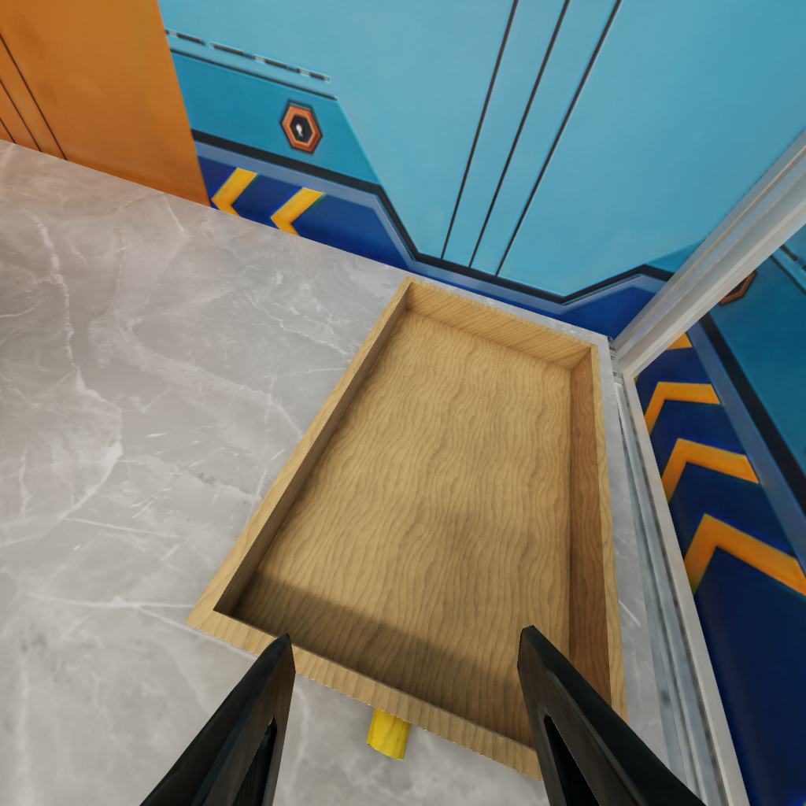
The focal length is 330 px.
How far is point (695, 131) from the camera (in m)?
0.283
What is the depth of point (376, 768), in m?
0.157
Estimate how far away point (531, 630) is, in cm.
7.9
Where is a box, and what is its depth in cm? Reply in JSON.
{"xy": [349, 545], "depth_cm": 20.9}
